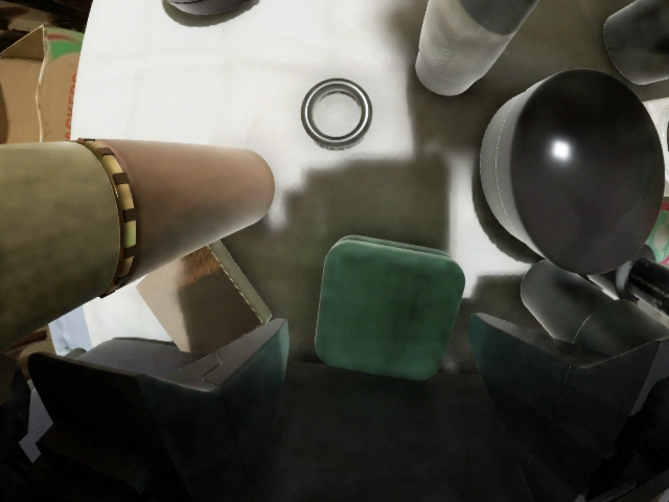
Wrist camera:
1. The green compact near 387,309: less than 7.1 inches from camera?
Yes.
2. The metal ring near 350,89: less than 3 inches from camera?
No.
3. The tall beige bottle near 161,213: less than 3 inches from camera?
Yes.
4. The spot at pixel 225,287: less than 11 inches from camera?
Yes.
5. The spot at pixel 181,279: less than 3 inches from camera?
No.
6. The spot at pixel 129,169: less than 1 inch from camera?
No.
